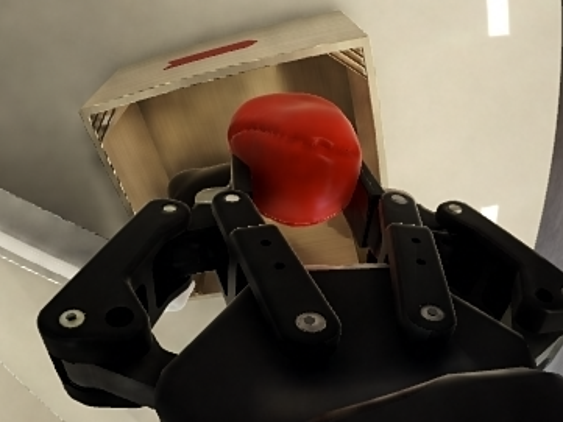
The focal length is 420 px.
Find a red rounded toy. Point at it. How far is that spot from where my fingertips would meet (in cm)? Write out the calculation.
Where the fingertips would meet: pixel (292, 173), depth ≈ 17.1 cm
Red rounded toy: pixel (311, 133), depth ≈ 13.0 cm
Forward = object depth - fingertip depth = 13.0 - 17.1 = -4.1 cm
Right of the fingertips ≈ 0.0 cm
Down from the fingertips ≈ -1.1 cm
Total distance = √(forward² + right² + down²) = √((-4.1)² + 0.0² + (-1.1)²) = 4.2 cm
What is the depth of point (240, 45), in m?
0.189
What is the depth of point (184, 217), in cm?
11.6
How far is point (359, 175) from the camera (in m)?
0.146
